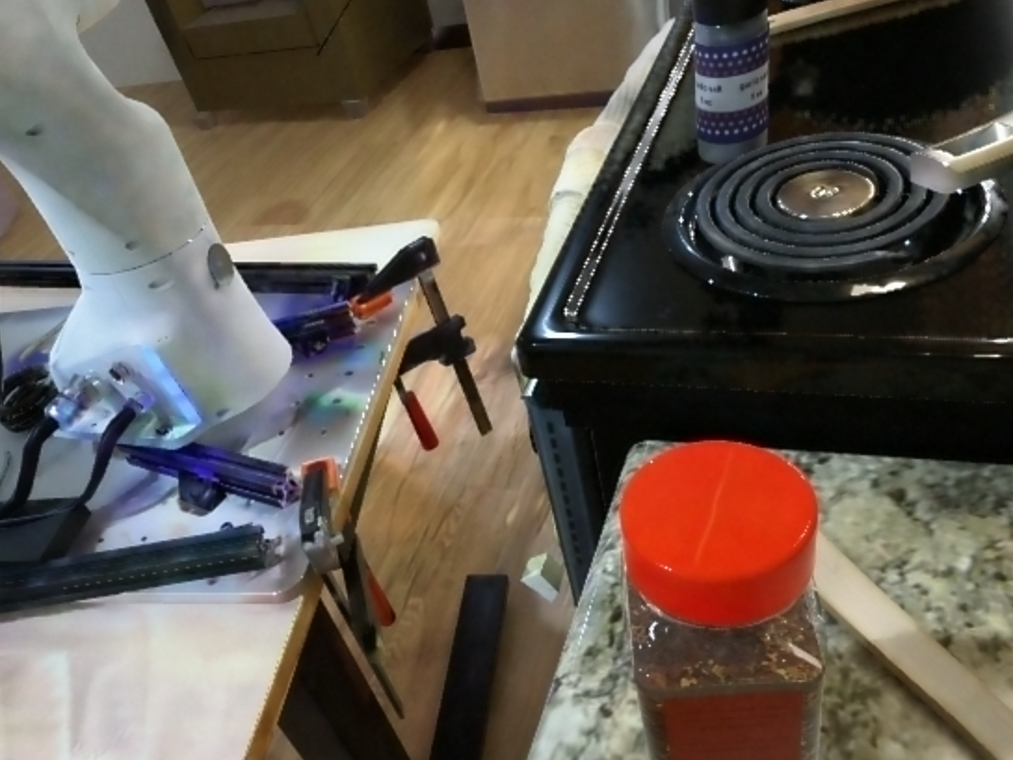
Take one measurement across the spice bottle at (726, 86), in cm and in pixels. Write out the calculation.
Actual size ≈ 4.4 cm
Edges: (695, 86), (767, 86)
Size in the image = 767 - 695 = 72 px
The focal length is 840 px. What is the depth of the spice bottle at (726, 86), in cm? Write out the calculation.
Distance = focal length · actual size / size in the image = 840 · 4.4 / 72 = 51.3 cm
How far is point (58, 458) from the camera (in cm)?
78.4
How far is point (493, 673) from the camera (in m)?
1.34
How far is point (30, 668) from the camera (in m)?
0.62
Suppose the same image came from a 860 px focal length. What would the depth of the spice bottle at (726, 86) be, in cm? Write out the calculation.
Distance = focal length · actual size / size in the image = 860 · 4.4 / 72 = 52.6 cm
